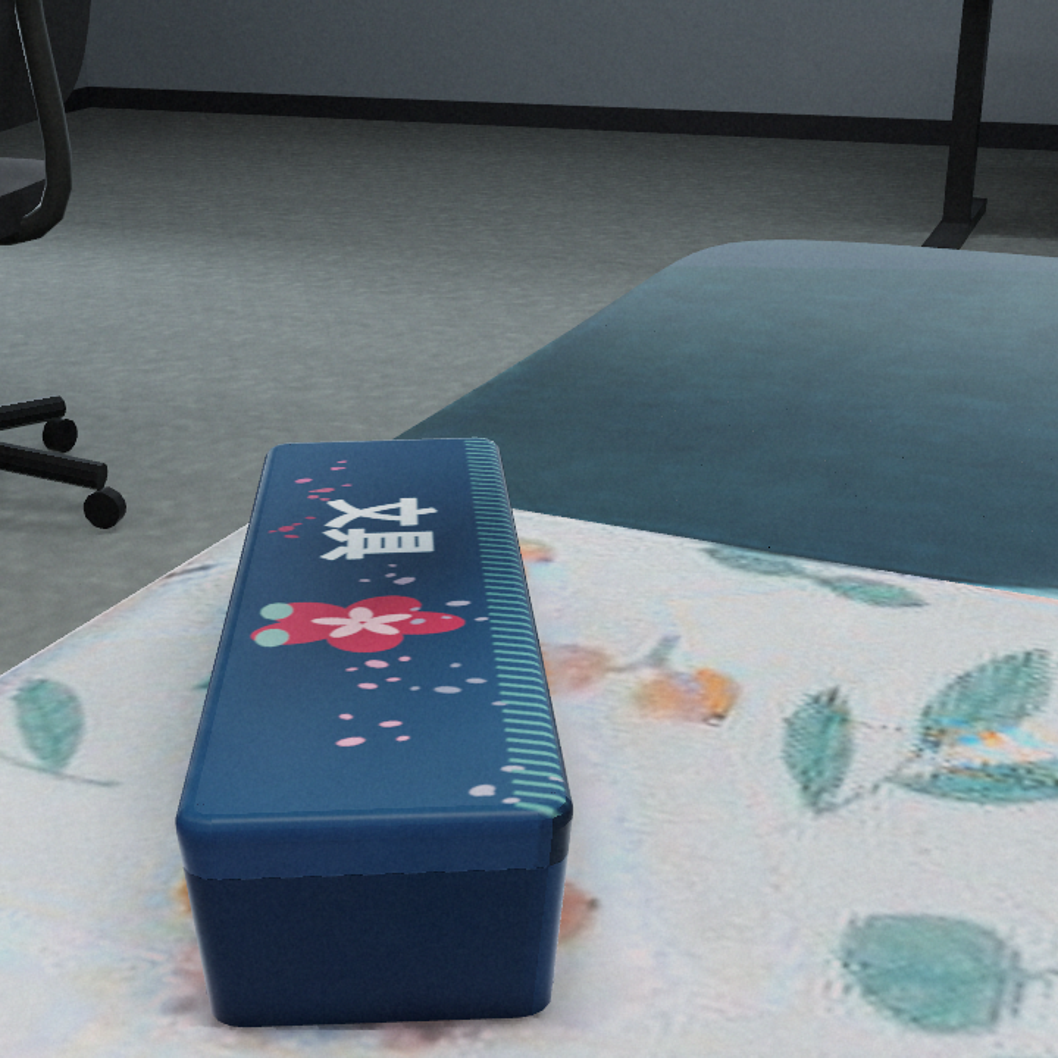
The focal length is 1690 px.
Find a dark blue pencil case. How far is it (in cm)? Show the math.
Location: (396, 970)
Edges: (198, 949), (558, 935)
Size in pixels = sqrt((558 - 198)^2 + (949 - 935)^2) = 360 px
Actual size: about 5.1 cm
Distance from the camera = focal length * actual size / size in pixels = 1690 * 5.1 / 360 = 23.9 cm
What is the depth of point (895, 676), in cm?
34.8
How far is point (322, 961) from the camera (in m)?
0.24
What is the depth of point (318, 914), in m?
0.24
